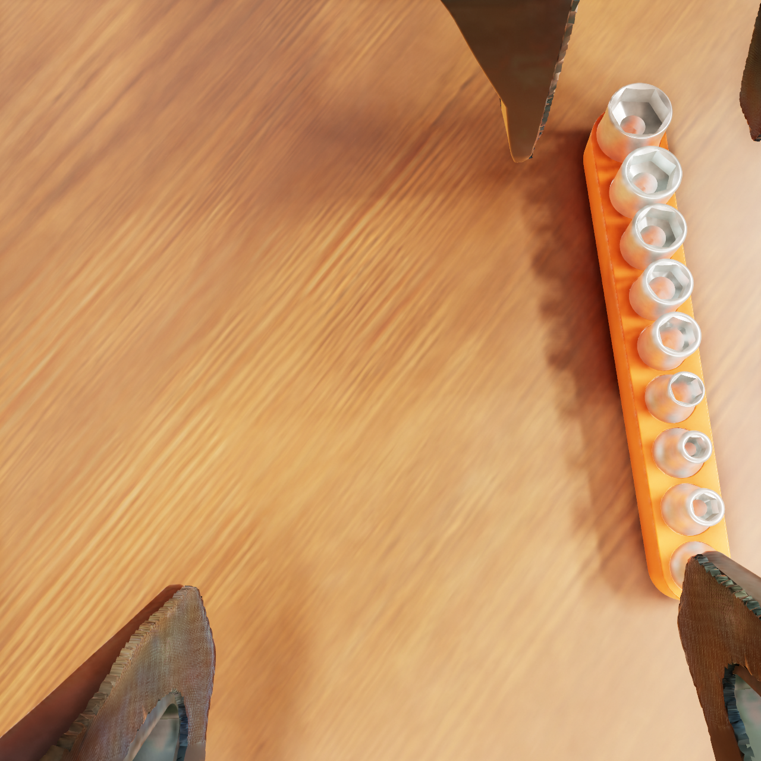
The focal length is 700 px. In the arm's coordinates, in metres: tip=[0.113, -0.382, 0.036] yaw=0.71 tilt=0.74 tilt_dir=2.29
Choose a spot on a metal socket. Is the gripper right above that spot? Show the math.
Metal socket: at (622, 123)
Spot straight below the gripper: (436, 576)
Error right in the image ≈ 0.056 m
Error up in the image ≈ 0.109 m
Image right, in the arm's axes = (cos(yaw), sin(yaw)) = (cos(0.71), sin(0.71)) = (0.758, 0.652)
Image up, in the arm's axes = (-sin(yaw), cos(yaw)) = (-0.652, 0.758)
Move = error right * image right + error up * image up = 0.056 * (0.758, 0.652) + 0.109 * (-0.652, 0.758) = (-0.029, 0.119) m
Target = tip + move = (0.113, -0.382) + (-0.029, 0.119) = (0.084, -0.263) m
Length of the move = sqrt((-0.029)^2 + 0.119^2) = 0.122 m
Lined up (within 0.02 m)? 0.122 >= 0.02, so no
